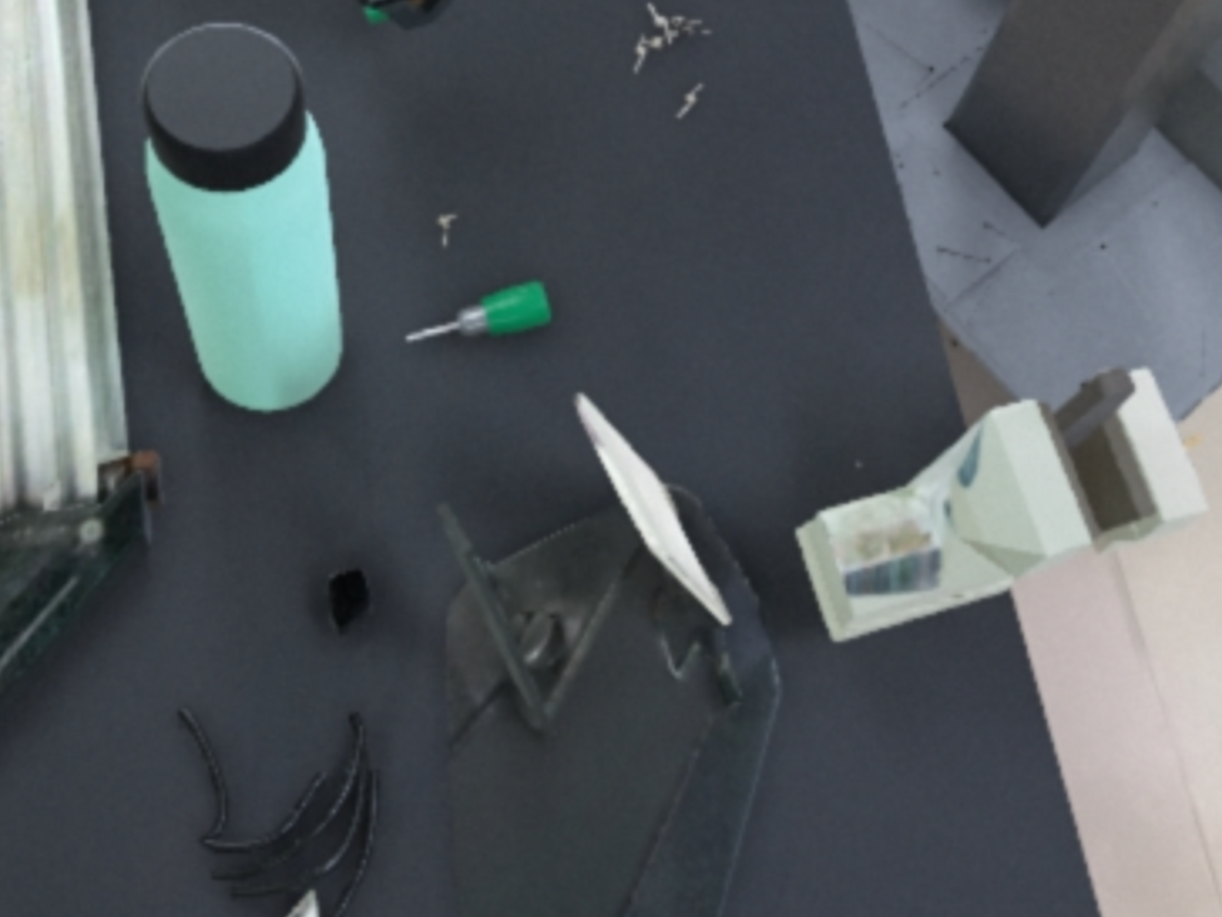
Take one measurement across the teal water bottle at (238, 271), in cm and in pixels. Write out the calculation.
Physical span ≈ 5.7 cm
Edges: (178, 281), (335, 255)
Apparent span = sqrt((335 - 178)^2 + (281 - 255)^2) = 159 px
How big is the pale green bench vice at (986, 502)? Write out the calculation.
Physical span ≈ 15.8 cm
Edges: (805, 567), (1177, 436)
Apparent span = sqrt((1177 - 805)^2 + (567 - 436)^2) = 394 px
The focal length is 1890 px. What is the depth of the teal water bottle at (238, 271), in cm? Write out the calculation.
Distance = focal length * physical span / apparent span = 1890 * 5.7 / 159 = 67.8 cm
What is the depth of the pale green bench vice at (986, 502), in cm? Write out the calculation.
Distance = focal length * physical span / apparent span = 1890 * 15.8 / 394 = 75.8 cm
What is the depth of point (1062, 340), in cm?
151.5
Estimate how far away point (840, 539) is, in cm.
73.6
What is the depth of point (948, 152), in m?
1.58
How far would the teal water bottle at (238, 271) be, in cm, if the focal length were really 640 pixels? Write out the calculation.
Distance = focal length * physical span / apparent span = 640 * 5.7 / 159 = 22.9 cm
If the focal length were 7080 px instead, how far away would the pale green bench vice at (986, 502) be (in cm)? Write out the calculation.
Distance = focal length * physical span / apparent span = 7080 * 15.8 / 394 = 283.9 cm
